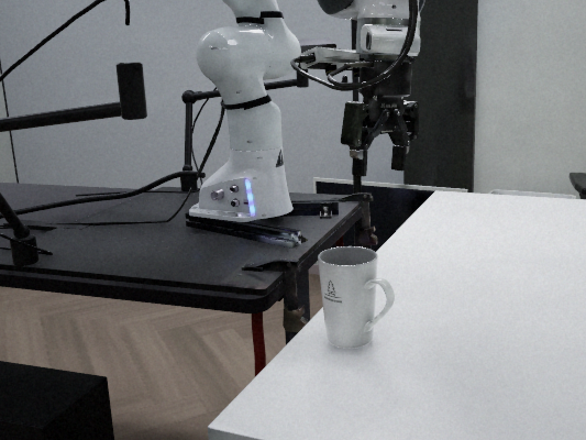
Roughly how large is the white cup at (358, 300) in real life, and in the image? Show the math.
Actual size ≈ 14.3 cm
Opposite edges: (352, 246), (363, 346)
Apparent size = √((363 - 352)² + (346 - 246)²) = 101 px
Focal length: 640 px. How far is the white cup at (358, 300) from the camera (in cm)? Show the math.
Distance from the camera = focal length · actual size / apparent size = 640 · 14.3 / 101 = 90.6 cm
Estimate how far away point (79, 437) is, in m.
1.447
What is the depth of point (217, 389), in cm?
220.4
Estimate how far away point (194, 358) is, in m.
2.438
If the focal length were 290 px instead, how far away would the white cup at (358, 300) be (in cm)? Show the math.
Distance from the camera = focal length · actual size / apparent size = 290 · 14.3 / 101 = 41.1 cm
